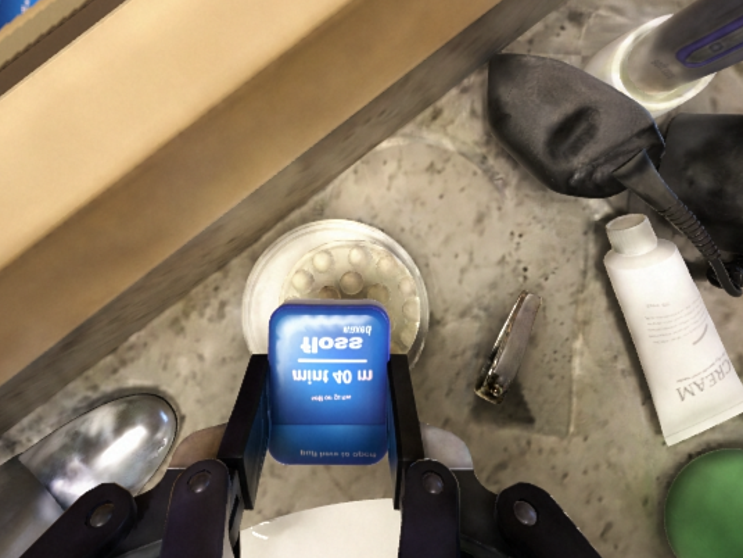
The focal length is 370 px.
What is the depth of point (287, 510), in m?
0.190
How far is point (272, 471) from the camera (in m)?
0.190
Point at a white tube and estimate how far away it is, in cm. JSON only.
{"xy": [697, 374], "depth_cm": 17.2}
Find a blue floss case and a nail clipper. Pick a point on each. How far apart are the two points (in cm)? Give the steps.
Blue floss case: at (343, 362), depth: about 11.8 cm
Nail clipper: at (509, 344), depth: about 17.9 cm
Difference across the image: about 7.9 cm
Depth difference = 17.9 - 11.8 = 6.1 cm
Total distance = sqrt(difference across the image^2 + depth difference^2) = sqrt(7.9^2 + 6.1^2) = 10.0 cm
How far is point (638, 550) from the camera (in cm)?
19.0
